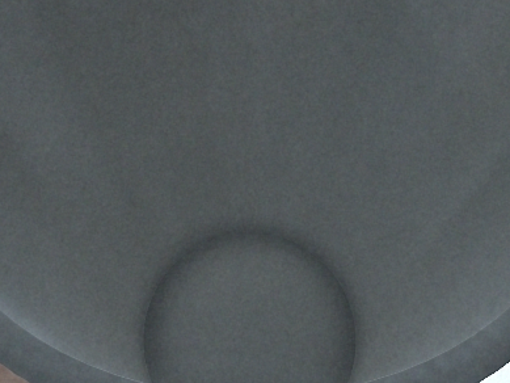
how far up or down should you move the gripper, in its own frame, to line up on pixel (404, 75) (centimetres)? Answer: up: 1.2 centimetres
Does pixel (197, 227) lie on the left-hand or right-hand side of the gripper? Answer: left
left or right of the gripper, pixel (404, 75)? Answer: right
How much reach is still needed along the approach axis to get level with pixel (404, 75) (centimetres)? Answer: approx. 1.6 centimetres
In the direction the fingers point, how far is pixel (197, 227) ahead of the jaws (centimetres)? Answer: approx. 4.5 centimetres
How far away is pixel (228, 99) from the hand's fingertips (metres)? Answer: approx. 0.034 metres
